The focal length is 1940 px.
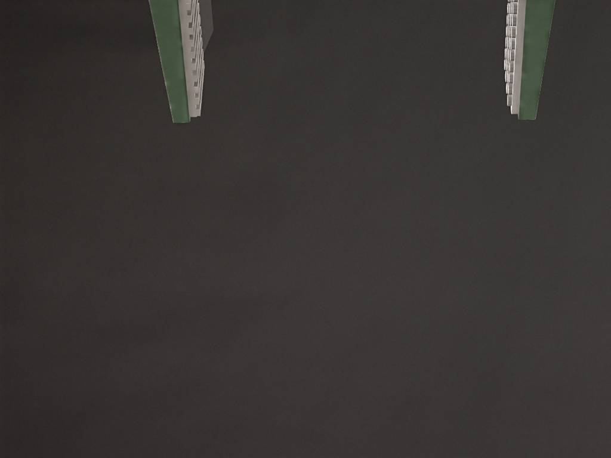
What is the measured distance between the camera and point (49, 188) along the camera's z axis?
1.900 m

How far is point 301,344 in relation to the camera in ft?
5.726

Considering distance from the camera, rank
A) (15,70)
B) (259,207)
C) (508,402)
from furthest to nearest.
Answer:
(15,70) > (259,207) > (508,402)

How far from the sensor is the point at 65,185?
6.243ft

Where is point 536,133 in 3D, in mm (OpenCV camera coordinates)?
(230, -95, 1933)

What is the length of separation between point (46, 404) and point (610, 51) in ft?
2.347

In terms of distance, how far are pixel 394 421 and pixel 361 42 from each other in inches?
20.25

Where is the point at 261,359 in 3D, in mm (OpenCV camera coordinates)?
(-39, 117, 1734)

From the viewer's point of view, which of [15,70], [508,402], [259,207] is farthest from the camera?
[15,70]

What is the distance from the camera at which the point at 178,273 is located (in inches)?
71.38

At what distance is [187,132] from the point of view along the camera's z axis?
1951mm

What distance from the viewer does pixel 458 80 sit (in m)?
1.994

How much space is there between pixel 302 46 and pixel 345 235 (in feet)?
0.936

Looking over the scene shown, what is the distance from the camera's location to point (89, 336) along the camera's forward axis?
176.1 centimetres

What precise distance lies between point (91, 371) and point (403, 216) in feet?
1.120

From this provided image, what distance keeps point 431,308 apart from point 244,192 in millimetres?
236

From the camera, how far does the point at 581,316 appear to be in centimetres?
175.8

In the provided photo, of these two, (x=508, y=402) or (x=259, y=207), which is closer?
(x=508, y=402)

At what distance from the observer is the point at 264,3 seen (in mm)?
2094

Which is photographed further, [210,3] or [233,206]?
[210,3]

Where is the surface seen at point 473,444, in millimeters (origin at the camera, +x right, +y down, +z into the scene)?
(144, 185, 1658)

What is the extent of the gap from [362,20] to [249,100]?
172 mm

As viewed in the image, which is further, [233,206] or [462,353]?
[233,206]
